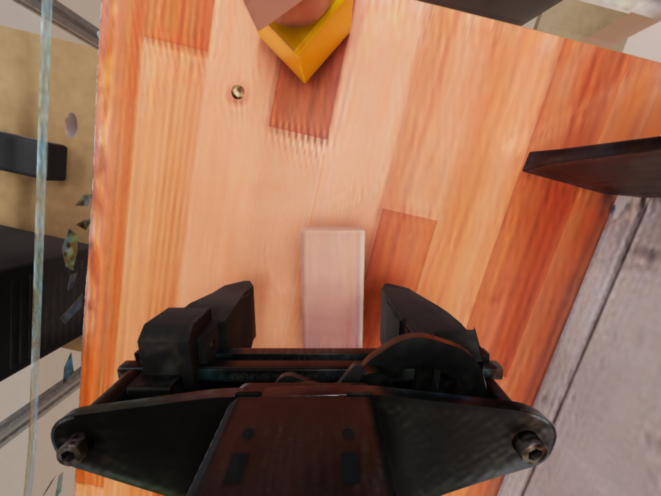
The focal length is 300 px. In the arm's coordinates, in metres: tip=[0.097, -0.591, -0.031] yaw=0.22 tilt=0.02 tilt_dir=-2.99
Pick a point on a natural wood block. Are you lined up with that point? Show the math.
Natural wood block: at (325, 290)
Going straight down, the gripper lands at: (319, 298)
Gap right in the image ≈ 0.003 m
Gap up in the image ≈ 0.003 m
Image right, in the arm's axes = (cos(yaw), sin(yaw)) = (cos(0.22), sin(0.22)) = (0.976, 0.218)
Image up, in the arm's axes = (-sin(yaw), cos(yaw)) = (-0.218, 0.976)
Move = gap right × image right + gap up × image up = 0.003 × (0.976, 0.218) + 0.003 × (-0.218, 0.976) = (0.002, 0.004) m
Target = tip + move = (0.097, -0.591) + (0.002, 0.004) = (0.099, -0.587) m
Distance to move = √(0.002² + 0.004²) = 0.004 m
Lined up (within 0.02 m)? 0.004 < 0.02, so yes
